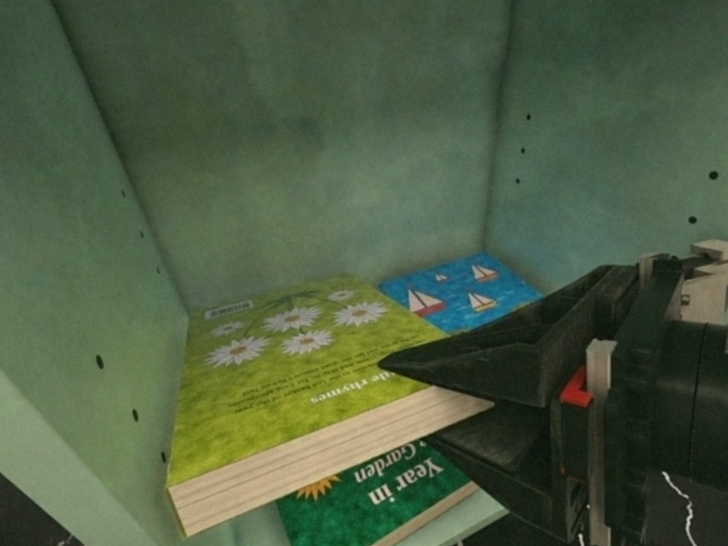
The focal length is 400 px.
lens-to-yellow green book at (271, 386) distance:
7.2 inches
lens-to-point at (363, 465) distance:
10.6 inches
lens-to-point at (542, 460) distance:
5.9 inches
lens-to-point at (121, 506) distance:
4.7 inches
lens-to-point at (712, 176) distance:
8.9 inches
lens-to-point at (556, 520) distance:
5.3 inches
measured depth of the point at (544, 129):
13.2 inches
depth reading for the point at (415, 510):
9.5 inches
